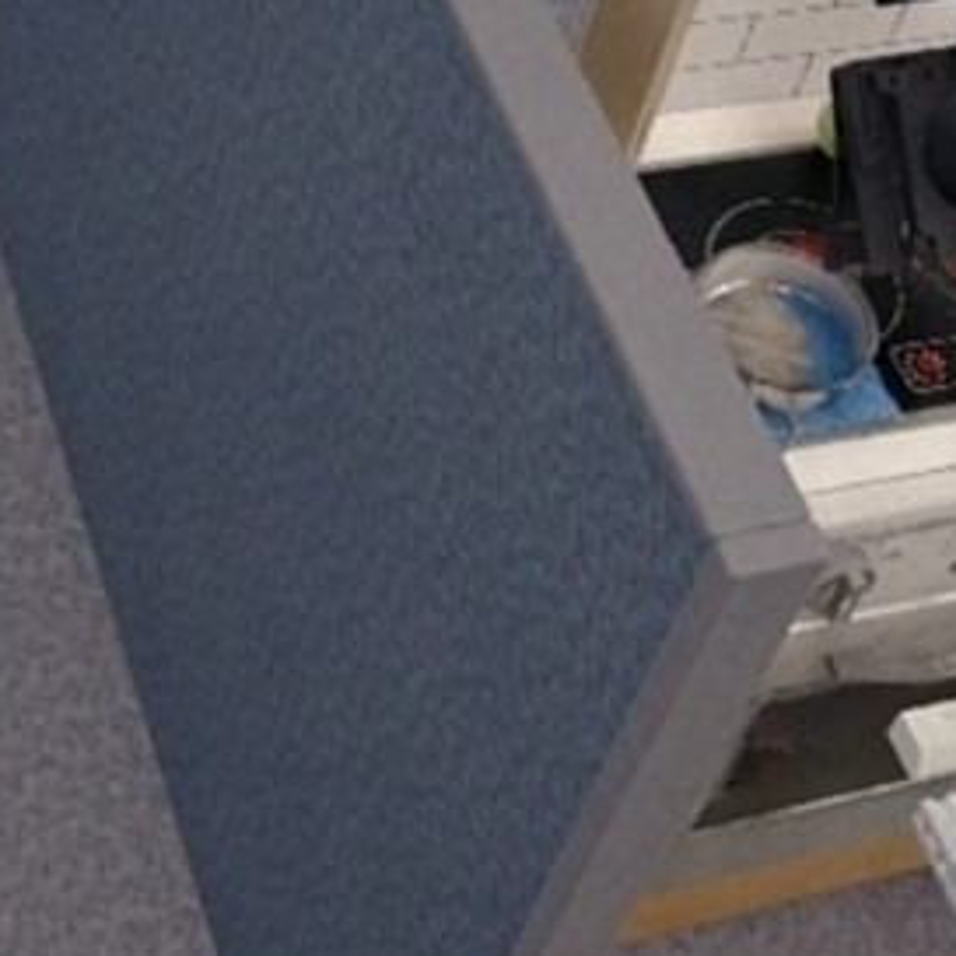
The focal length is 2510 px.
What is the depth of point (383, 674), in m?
1.313
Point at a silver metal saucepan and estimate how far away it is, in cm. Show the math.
Position in the image: (775, 344)
Edge pixels: (751, 241), (836, 398)
Span in the image = √((836 − 751)² + (398 − 241)²) = 179 px
Physical span ≈ 9.6 cm
Depth = focal length × physical span ÷ span in the image = 2510 × 9.6 ÷ 179 = 134.6 cm
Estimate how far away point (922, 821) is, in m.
1.179
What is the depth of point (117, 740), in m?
1.815
